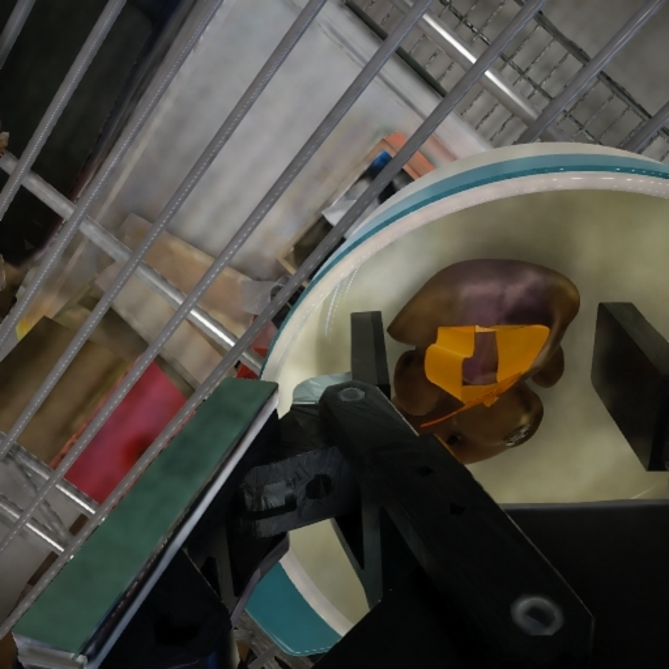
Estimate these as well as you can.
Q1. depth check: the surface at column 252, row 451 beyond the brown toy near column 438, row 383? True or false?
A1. False

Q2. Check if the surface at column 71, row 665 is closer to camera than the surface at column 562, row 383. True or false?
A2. True

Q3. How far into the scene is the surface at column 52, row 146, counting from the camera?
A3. It's 22.8 inches away.

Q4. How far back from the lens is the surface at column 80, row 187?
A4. About 23.6 inches.

